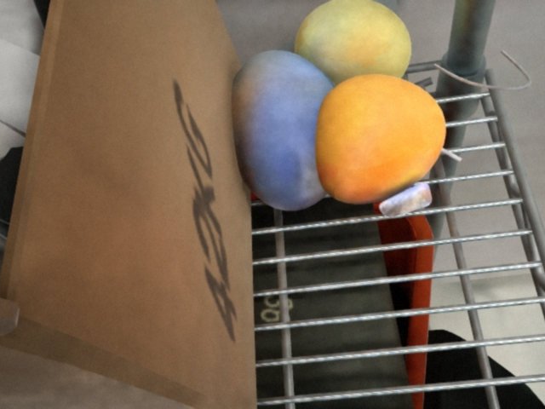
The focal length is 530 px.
[request] What is the distance between the camera and the spot at (x=87, y=231)?
[reply] 127 millimetres.
[request] Please report the distance between the lens and the spot at (x=485, y=95).
[reply] 348 millimetres.
[request] Is the spot at (x=292, y=270) nearer the camera than the spot at (x=388, y=278), or is it the reverse?
[reply] The spot at (x=388, y=278).
[request] Which is further into the scene, the spot at (x=241, y=13) or the spot at (x=511, y=246)?
[reply] The spot at (x=511, y=246).
